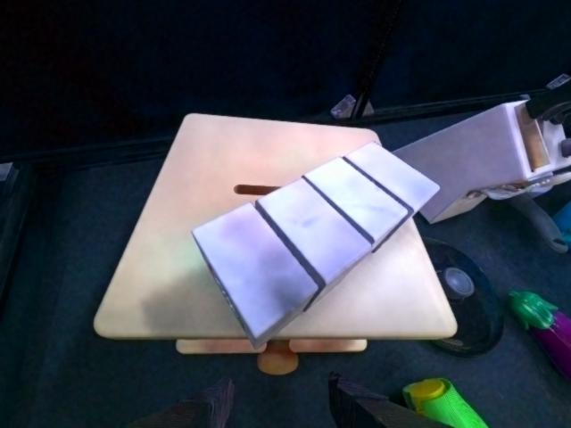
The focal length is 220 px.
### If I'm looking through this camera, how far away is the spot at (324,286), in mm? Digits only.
63

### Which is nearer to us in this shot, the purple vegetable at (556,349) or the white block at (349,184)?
white block

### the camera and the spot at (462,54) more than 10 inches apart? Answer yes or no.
yes

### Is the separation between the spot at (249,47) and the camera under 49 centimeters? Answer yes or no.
yes

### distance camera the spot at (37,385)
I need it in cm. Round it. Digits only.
15

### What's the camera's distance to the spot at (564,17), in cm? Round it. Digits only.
38

